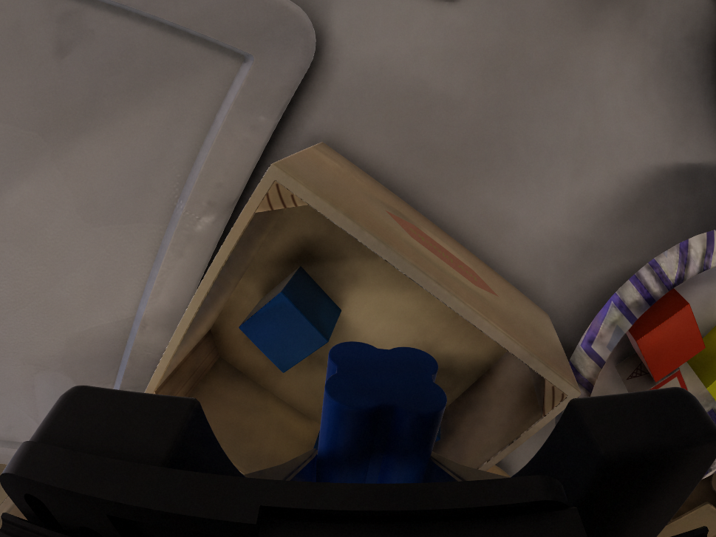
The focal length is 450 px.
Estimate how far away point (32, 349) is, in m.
0.194
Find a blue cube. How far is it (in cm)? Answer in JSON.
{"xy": [292, 309], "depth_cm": 18.0}
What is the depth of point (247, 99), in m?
0.162
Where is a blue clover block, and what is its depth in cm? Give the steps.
Position in the image: (355, 433)
Edges: (322, 410), (441, 423)
Size in the image = √((441 - 322)² + (423 - 410)²) = 120 px
Physical size ≈ 3.4 cm
Depth = focal length · physical size / size in the image = 450 · 3.4 / 120 = 12.8 cm
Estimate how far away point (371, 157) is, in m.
0.185
